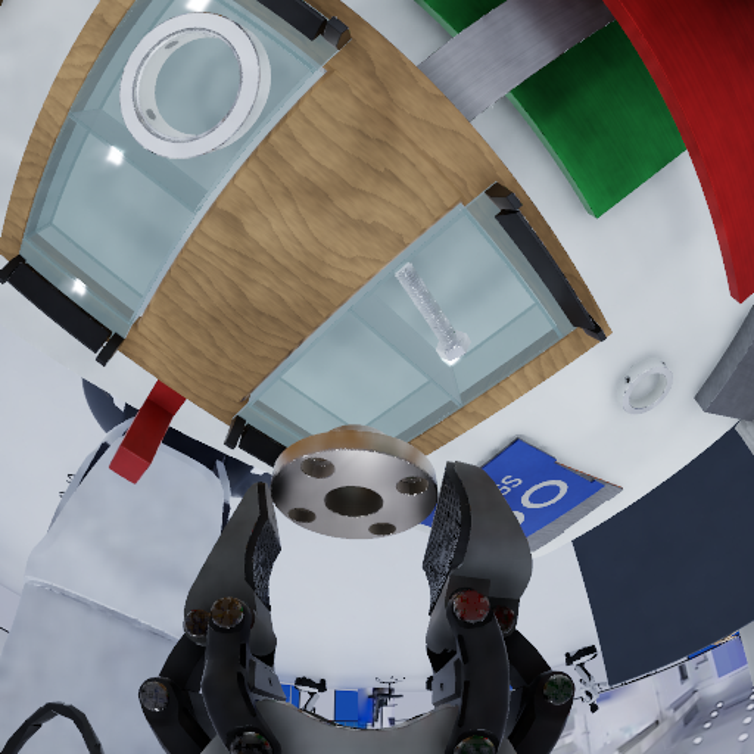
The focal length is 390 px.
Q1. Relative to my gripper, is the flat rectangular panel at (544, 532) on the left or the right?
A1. Right

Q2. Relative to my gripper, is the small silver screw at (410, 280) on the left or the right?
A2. Right

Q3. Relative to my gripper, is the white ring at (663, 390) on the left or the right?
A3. Right

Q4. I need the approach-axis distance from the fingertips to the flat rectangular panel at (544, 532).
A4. ~11.3 centimeters

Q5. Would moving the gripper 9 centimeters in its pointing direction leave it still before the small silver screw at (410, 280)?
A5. Nope

